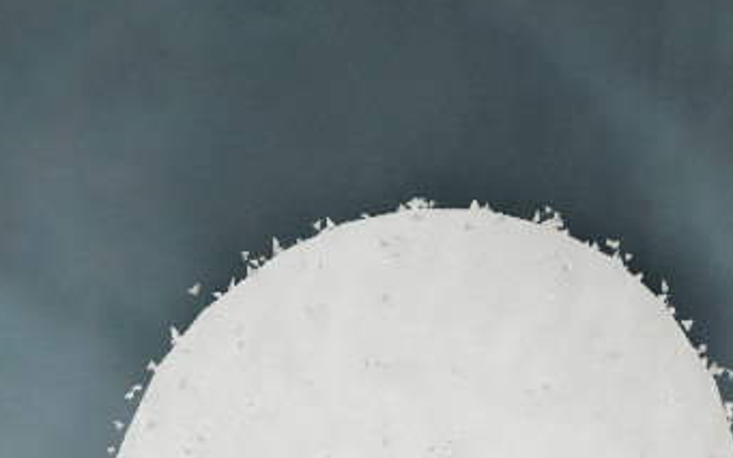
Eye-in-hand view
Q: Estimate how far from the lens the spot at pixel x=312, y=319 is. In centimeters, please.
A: 9.7 centimeters
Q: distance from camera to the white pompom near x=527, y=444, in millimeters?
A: 89 millimeters
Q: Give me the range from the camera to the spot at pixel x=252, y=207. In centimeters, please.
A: 13.5 centimeters
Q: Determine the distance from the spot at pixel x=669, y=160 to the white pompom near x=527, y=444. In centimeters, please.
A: 4.8 centimeters
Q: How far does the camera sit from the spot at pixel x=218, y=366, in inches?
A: 3.9 inches
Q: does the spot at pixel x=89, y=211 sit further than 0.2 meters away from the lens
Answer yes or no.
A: no
